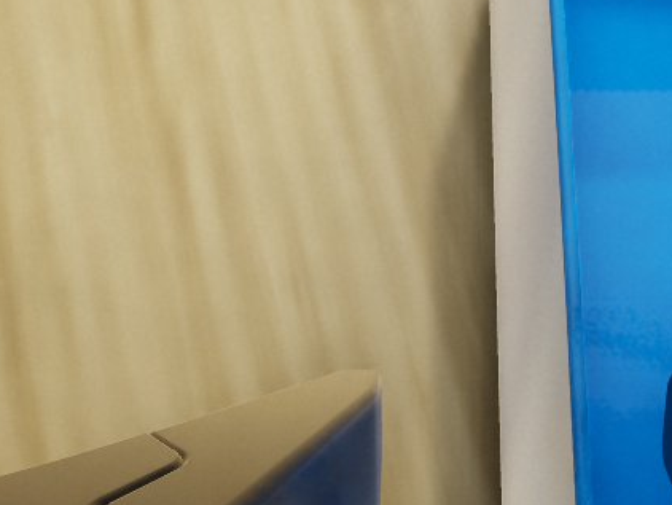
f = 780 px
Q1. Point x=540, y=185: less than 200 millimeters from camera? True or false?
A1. true

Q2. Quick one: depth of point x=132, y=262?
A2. 122 millimeters

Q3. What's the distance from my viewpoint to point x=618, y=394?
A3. 112 millimeters

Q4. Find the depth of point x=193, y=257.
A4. 122 millimeters

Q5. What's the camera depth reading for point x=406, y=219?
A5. 120 millimeters

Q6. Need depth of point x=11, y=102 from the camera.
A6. 127 millimeters

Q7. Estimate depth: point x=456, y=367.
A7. 117 millimeters

